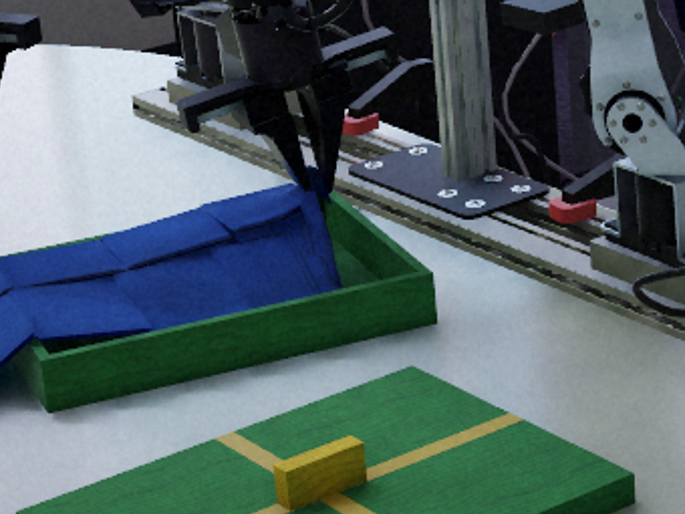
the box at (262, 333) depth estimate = 171 cm
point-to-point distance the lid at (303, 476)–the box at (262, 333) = 26 cm
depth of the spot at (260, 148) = 210 cm
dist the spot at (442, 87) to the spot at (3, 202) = 40 cm
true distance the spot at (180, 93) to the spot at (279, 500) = 81 cm
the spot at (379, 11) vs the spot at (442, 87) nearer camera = the spot at (442, 87)
